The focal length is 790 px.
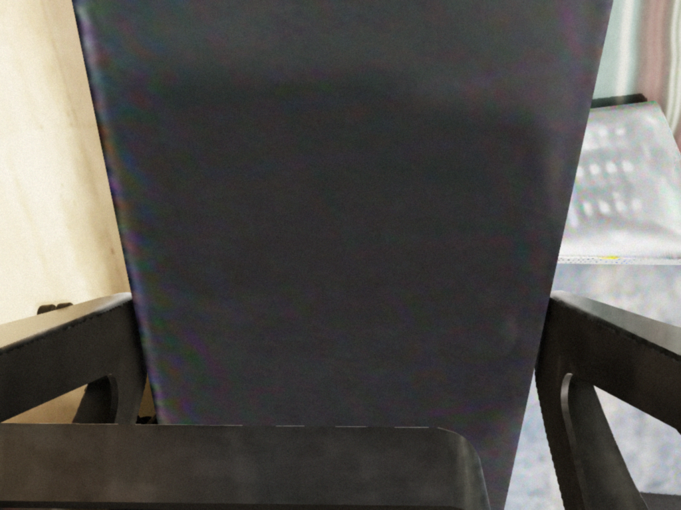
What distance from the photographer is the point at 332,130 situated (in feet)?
0.366

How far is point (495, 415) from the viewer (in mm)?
139

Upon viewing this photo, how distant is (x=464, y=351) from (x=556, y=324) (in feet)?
0.054

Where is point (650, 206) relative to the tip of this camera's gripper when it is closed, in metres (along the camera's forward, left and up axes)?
(0.202, -0.135, 0.034)

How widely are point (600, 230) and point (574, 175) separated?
244 millimetres

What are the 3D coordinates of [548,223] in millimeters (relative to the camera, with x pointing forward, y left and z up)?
(119, -32, 5)

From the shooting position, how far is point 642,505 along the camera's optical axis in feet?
0.372

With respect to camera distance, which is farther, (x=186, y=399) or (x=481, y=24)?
(x=186, y=399)

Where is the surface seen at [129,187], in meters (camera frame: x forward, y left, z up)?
(0.116, 0.031, 0.010)

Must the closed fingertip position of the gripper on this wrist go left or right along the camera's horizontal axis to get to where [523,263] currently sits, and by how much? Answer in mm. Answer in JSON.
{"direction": "right", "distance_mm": 29}

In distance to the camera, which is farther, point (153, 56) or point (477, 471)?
point (153, 56)

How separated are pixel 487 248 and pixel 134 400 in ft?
0.208

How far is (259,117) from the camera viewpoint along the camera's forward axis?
0.363 ft

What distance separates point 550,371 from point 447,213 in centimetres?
3.2

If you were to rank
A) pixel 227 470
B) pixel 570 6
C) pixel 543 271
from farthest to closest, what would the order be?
pixel 543 271 > pixel 570 6 > pixel 227 470

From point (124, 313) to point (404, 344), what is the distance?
0.046 m

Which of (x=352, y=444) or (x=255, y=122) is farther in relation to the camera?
(x=255, y=122)

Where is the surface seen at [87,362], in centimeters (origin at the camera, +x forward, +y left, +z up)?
(11.1, 3.6, -1.5)

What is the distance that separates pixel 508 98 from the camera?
109 mm

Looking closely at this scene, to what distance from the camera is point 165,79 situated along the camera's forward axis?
108 millimetres

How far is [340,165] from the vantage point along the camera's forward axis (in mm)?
114

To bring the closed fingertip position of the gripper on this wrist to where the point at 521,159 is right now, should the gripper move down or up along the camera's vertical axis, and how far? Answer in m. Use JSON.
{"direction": "up", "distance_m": 0.026}

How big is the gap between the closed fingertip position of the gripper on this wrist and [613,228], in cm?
24.0

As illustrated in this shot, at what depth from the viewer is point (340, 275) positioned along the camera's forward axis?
12.4 centimetres

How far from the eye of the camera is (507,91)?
109 millimetres

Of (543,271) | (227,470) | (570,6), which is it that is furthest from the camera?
(543,271)

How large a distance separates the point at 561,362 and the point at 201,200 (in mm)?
60
